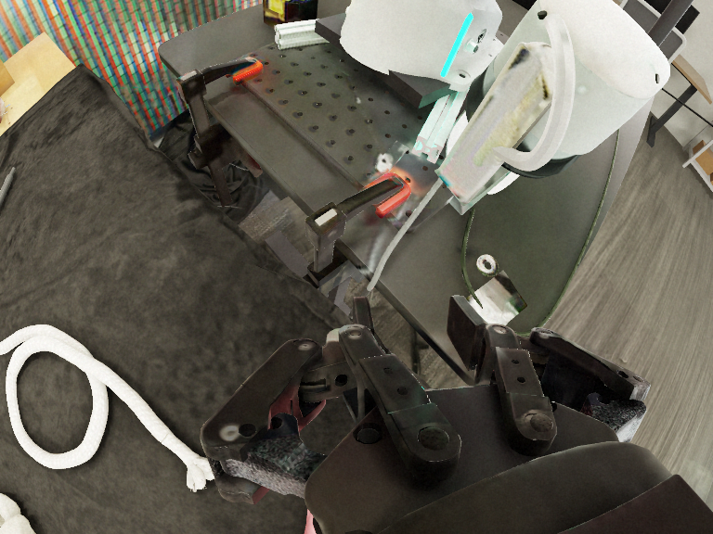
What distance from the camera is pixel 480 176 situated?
203mm

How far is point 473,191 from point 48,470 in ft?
1.399

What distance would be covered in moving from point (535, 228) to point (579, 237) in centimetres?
6.7

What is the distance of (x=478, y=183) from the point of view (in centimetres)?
20.8

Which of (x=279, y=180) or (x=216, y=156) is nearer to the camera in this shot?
(x=279, y=180)

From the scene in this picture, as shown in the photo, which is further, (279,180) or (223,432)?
(279,180)

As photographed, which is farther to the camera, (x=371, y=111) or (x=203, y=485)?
(x=371, y=111)

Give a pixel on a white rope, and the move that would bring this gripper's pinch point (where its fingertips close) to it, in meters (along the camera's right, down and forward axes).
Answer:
(49, 337), offset (-0.285, 0.036, 0.029)

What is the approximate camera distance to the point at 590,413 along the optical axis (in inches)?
3.19

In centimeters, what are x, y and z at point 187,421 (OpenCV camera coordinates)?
(-12.9, 11.9, 22.1)

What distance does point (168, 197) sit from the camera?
280 mm

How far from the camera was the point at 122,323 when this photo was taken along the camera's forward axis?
239mm

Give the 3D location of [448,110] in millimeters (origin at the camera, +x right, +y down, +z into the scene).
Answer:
(96, -163, 320)

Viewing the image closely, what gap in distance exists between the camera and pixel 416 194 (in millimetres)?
295

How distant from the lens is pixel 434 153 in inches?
12.09

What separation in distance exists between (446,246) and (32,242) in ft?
1.407

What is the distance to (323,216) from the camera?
0.781 ft

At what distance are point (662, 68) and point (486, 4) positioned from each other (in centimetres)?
21.1
